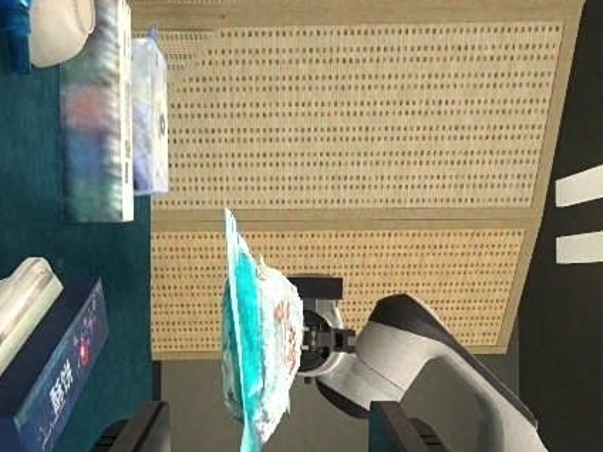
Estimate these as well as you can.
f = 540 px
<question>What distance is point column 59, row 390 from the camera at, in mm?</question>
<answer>366 millimetres</answer>
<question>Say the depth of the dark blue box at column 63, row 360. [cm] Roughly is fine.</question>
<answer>37 centimetres</answer>
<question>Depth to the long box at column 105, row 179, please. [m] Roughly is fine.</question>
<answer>0.65 metres</answer>
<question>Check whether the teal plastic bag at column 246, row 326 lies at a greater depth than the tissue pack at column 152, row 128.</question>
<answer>no</answer>
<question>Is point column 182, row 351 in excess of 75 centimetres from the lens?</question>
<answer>yes</answer>
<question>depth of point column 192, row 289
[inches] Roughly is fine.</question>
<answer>60 inches</answer>
